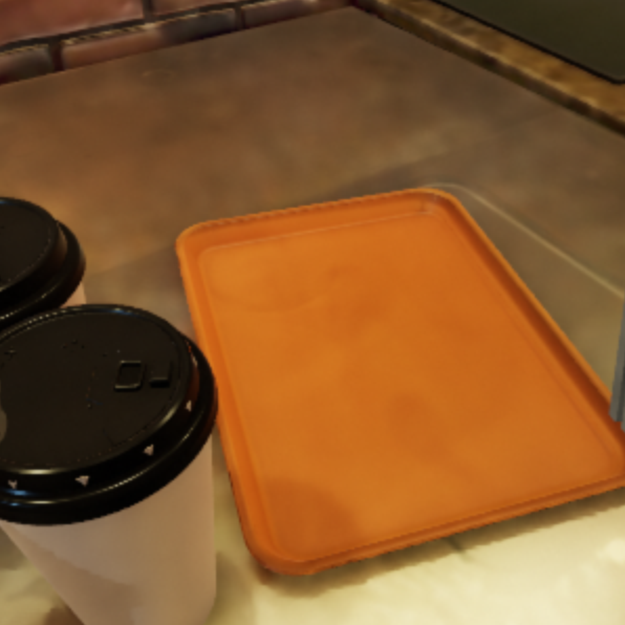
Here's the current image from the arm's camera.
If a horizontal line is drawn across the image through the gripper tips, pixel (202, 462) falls below it.
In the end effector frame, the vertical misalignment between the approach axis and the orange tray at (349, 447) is 16 centimetres down.
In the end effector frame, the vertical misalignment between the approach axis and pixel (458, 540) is 18 centimetres down.
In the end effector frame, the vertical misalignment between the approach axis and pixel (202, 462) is 9 centimetres down.
